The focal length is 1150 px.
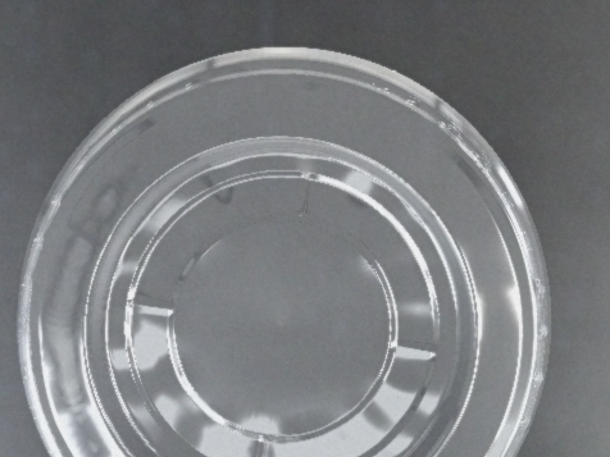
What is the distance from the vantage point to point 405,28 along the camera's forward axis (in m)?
0.101

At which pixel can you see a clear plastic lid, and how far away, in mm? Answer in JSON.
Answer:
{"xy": [286, 389], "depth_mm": 98}

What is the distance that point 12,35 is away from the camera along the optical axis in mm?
102

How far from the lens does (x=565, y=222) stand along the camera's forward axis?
10.2 centimetres

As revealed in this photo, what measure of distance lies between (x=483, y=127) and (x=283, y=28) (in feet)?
0.065

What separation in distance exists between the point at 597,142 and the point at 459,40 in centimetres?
1.5

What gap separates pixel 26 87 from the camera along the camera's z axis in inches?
4.03

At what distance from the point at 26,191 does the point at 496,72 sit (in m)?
0.043

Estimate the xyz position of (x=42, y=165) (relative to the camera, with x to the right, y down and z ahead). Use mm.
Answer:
(-23, -6, 103)

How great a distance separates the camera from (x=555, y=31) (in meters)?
0.101

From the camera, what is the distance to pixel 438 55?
10.1cm

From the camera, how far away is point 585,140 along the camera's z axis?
10.1cm

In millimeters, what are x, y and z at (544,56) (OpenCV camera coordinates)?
(21, -15, 101)

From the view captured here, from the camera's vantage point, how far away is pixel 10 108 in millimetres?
102
